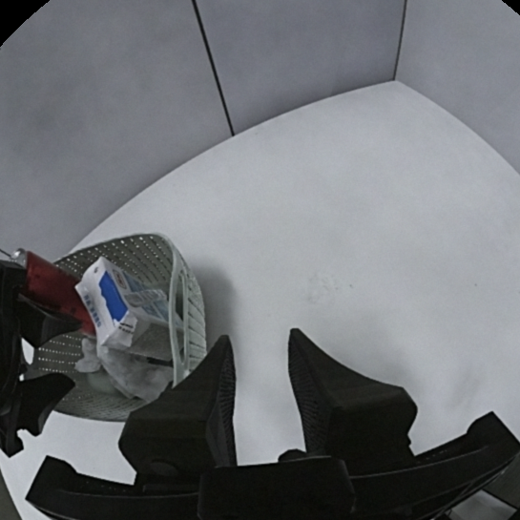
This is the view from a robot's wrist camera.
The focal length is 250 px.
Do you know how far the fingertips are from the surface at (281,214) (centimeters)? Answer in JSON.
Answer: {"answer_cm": 20.3}
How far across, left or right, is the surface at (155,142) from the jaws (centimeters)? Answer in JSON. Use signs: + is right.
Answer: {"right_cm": -13.5}
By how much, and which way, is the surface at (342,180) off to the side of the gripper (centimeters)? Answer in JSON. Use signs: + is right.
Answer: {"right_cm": 11.3}
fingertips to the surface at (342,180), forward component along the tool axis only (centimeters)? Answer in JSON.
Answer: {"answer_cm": 21.0}
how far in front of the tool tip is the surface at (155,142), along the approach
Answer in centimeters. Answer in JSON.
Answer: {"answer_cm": 25.1}
